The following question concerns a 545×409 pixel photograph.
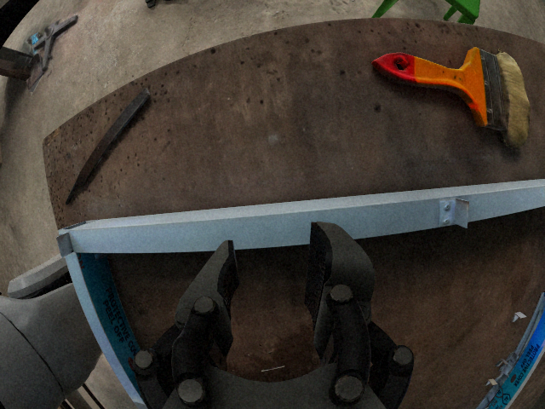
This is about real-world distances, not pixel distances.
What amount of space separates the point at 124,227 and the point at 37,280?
1.140ft

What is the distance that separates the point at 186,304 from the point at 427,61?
28.0 cm

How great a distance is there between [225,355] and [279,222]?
4.01 inches

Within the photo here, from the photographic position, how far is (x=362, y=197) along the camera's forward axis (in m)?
0.205

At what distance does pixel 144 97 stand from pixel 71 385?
0.466 m

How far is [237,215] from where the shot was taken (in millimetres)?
182

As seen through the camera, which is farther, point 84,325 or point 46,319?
point 84,325

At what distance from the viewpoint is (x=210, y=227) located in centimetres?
17.7

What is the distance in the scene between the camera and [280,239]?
17.5cm

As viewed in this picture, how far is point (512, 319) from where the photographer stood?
23.1cm

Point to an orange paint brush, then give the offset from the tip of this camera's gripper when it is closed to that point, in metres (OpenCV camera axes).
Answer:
[493,77], offset (0.256, -0.169, 0.035)

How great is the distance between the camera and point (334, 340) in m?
0.066

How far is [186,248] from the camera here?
18.1 cm

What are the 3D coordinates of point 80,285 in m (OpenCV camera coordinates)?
(-0.216, 0.092, 0.201)

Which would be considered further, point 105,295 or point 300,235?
point 105,295

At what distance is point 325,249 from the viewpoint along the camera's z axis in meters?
0.087

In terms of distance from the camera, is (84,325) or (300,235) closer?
(300,235)

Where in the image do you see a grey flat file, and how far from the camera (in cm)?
[98,152], 22.4 cm

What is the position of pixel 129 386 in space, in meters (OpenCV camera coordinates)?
(-0.198, 0.252, 0.225)
